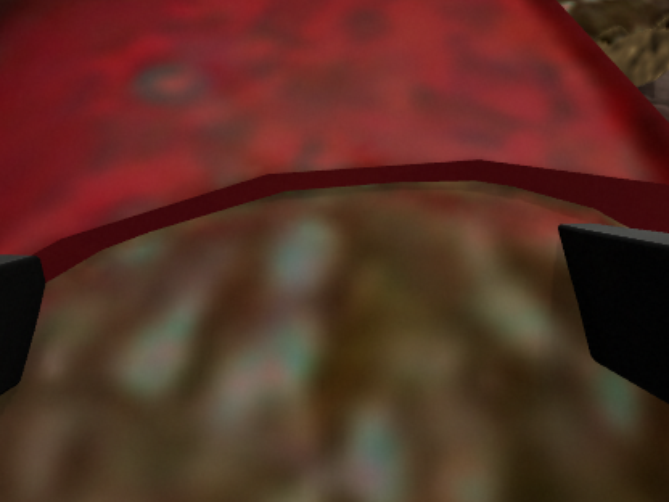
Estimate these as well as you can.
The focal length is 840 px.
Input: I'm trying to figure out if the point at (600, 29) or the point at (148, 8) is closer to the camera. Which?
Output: point at (148, 8)
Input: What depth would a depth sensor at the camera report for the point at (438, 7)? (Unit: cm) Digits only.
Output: 8.4
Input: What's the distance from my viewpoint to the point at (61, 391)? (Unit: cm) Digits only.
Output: 6.4
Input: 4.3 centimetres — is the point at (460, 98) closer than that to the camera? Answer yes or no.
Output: No.
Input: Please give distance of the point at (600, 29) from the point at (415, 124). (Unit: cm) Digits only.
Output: 22.5
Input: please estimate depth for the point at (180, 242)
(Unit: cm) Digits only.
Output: 7.1
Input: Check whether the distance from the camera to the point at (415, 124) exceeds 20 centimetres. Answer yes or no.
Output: No.
